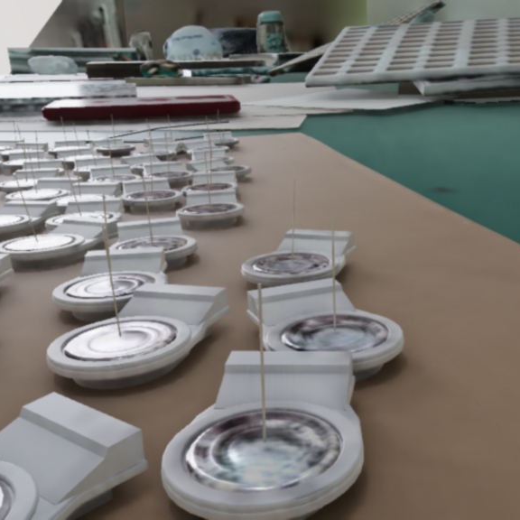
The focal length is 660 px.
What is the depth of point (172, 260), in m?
0.16
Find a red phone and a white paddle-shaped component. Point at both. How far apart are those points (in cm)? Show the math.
Red phone: pixel (131, 106), depth ≈ 56.2 cm
White paddle-shaped component: pixel (143, 326), depth ≈ 10.6 cm
Gap in the image plane ≈ 21.1 cm
Depth gap = 56.2 − 10.6 = 45.6 cm
Total distance = √(gap in the image plane² + depth gap²) = √(21.1² + 45.6²) = 50.2 cm
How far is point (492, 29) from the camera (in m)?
0.82
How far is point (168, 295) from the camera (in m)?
0.11
